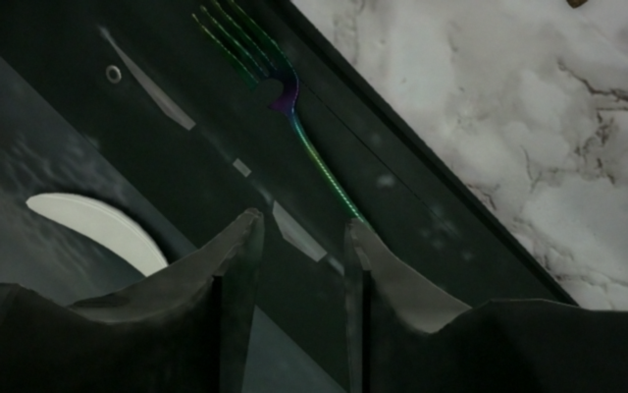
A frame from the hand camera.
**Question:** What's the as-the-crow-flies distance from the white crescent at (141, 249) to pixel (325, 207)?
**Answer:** 119 millimeters

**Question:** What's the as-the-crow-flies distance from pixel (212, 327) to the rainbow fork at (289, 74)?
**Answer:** 152 millimeters

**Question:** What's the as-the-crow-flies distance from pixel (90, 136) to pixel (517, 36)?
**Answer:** 231 millimeters

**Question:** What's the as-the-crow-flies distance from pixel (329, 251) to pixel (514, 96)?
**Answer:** 118 millimeters

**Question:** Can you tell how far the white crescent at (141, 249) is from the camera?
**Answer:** 285 millimeters

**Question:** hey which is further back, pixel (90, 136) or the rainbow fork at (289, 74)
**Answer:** pixel (90, 136)

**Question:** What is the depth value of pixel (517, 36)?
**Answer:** 186 millimeters

